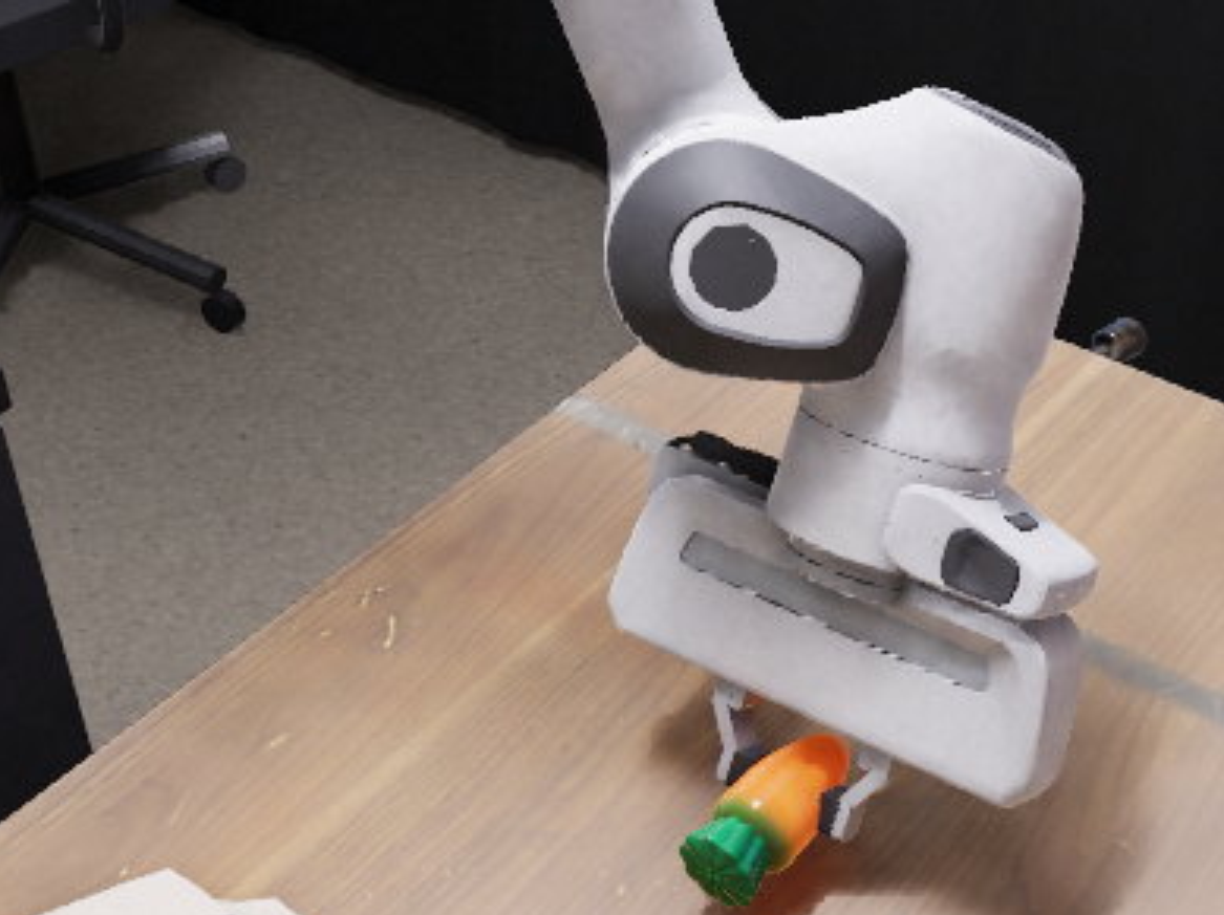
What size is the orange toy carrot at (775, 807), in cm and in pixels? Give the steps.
Actual size ≈ 8.7 cm
Opposite edges: (701, 886), (839, 741)
Apparent size = √((839 - 701)² + (886 - 741)²) = 200 px
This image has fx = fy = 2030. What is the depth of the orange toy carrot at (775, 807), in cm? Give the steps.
Distance from the camera = focal length × actual size / apparent size = 2030 × 8.7 / 200 = 88.3 cm
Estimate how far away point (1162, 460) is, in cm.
107.6
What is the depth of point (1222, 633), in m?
0.972
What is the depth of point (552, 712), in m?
0.930
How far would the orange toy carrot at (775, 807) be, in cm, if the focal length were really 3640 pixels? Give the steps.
Distance from the camera = focal length × actual size / apparent size = 3640 × 8.7 / 200 = 158.3 cm
